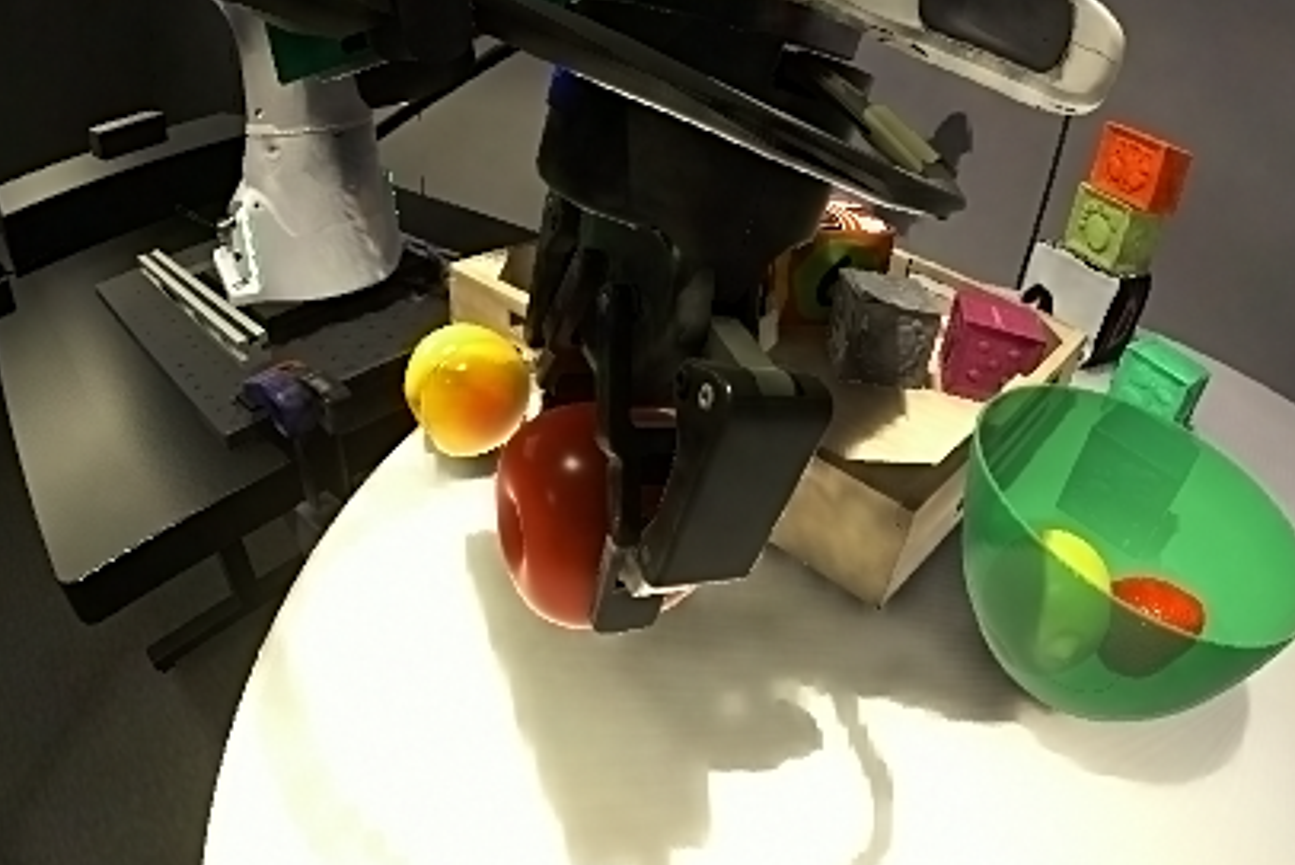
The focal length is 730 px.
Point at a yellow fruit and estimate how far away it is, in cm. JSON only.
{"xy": [467, 419], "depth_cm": 30.5}
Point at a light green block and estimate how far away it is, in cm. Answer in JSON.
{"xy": [1114, 221], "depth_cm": 44.7}
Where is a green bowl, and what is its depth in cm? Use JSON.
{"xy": [1063, 652], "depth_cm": 20.9}
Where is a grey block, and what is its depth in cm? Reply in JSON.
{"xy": [872, 304], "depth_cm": 39.6}
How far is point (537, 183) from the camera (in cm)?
148.7
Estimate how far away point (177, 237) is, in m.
0.763
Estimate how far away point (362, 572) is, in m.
0.274
